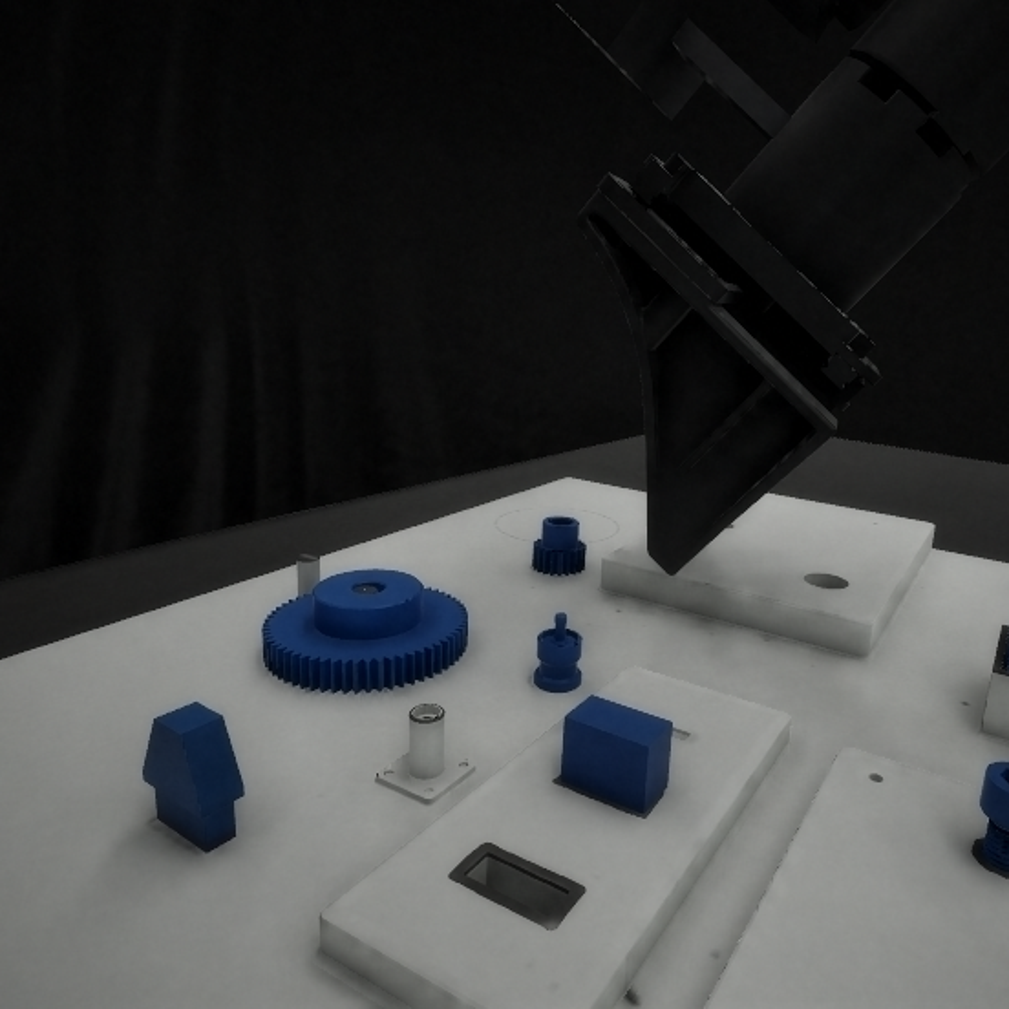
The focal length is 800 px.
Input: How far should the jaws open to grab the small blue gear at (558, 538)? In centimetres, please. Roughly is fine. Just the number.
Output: 2
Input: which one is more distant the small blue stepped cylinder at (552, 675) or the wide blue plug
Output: small blue stepped cylinder
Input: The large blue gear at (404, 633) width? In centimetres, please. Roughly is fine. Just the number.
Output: 6
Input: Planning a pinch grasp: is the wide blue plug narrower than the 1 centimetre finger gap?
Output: no
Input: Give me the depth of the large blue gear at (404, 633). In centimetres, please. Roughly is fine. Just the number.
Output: 25
